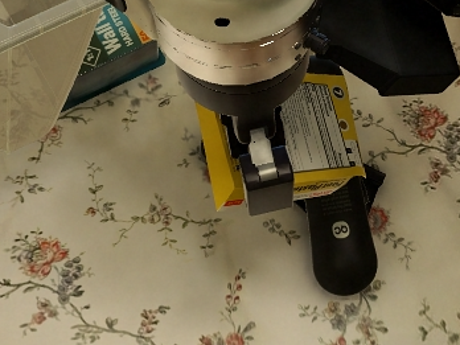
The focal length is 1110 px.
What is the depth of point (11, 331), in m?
0.831
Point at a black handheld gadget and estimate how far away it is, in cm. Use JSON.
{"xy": [354, 250], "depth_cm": 86.6}
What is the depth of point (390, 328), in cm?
88.9
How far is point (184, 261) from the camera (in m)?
0.875
